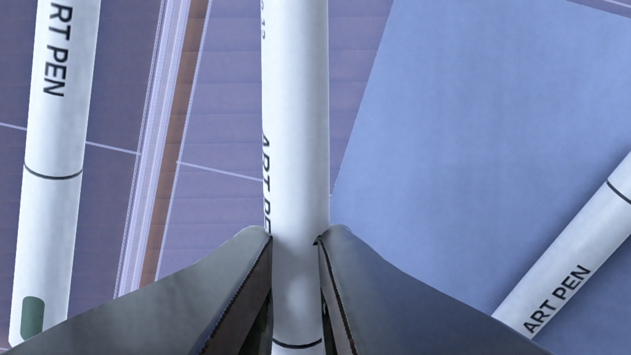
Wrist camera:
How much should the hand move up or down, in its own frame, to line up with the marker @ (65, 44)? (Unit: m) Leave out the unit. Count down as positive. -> -0.035
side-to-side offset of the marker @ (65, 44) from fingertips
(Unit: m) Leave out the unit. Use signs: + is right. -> -0.044
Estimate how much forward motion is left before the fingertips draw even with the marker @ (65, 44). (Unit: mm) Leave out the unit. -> 18
